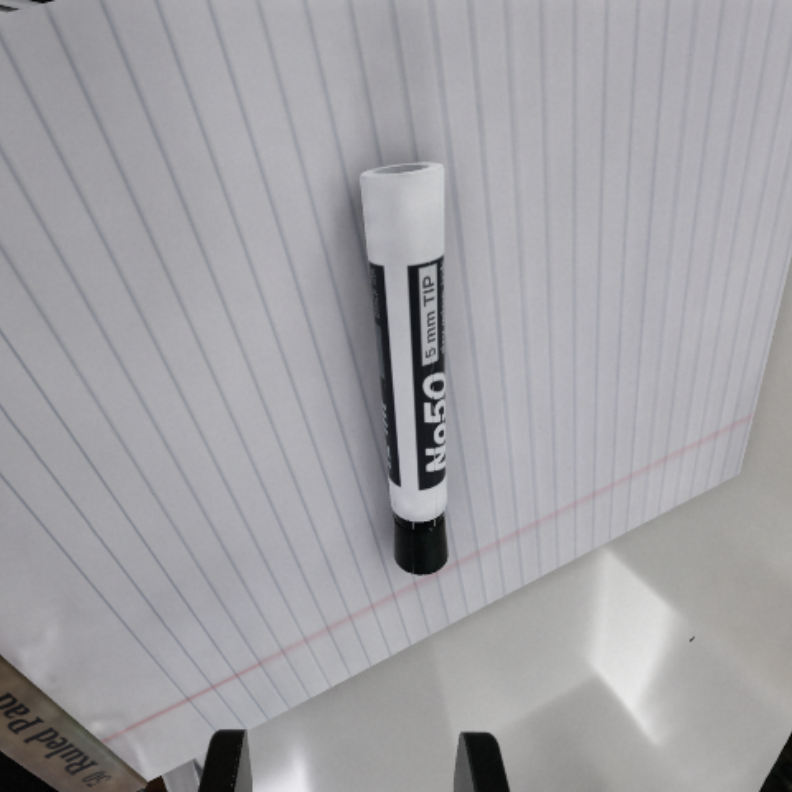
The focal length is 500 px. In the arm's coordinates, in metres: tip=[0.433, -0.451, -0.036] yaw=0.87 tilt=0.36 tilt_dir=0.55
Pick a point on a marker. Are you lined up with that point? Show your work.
Marker: pixel (400, 296)
Going straight down, the gripper lands at: (284, 553)
Error right in the image ≈ 0.026 m
Error up in the image ≈ 0.084 m
Image right, in the arm's axes = (cos(yaw), sin(yaw)) = (cos(0.87), sin(0.87)) = (0.645, 0.764)
Image up, in the arm's axes = (-sin(yaw), cos(yaw)) = (-0.764, 0.645)
Move = error right × image right + error up × image up = 0.026 × (0.645, 0.764) + 0.084 × (-0.764, 0.645) = (-0.047, 0.074) m
Goal = tip + move = (0.433, -0.451) + (-0.047, 0.074) = (0.386, -0.377) m
Length of the move = √((-0.047)² + 0.074²) = 0.088 m
Lined up (within 0.02 m)? 0.088 ≥ 0.02, so no
